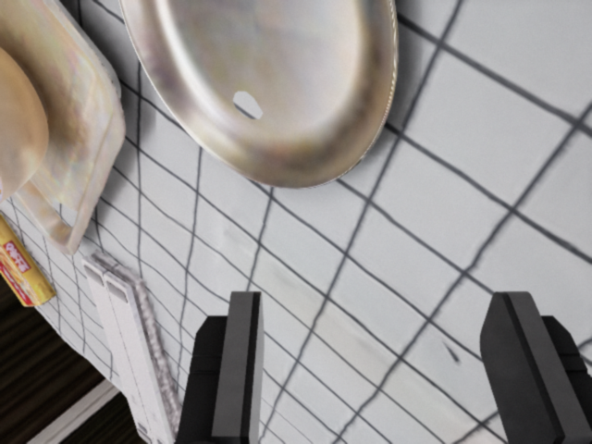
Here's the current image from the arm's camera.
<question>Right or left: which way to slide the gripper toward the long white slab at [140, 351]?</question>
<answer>left</answer>
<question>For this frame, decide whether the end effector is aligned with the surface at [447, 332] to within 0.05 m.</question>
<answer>No</answer>
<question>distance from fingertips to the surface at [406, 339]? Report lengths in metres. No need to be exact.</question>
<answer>0.15</answer>
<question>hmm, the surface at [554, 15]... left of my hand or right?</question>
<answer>right</answer>
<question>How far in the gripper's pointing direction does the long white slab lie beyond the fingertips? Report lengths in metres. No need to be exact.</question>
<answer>0.21</answer>
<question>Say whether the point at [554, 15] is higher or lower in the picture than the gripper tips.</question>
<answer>Higher</answer>
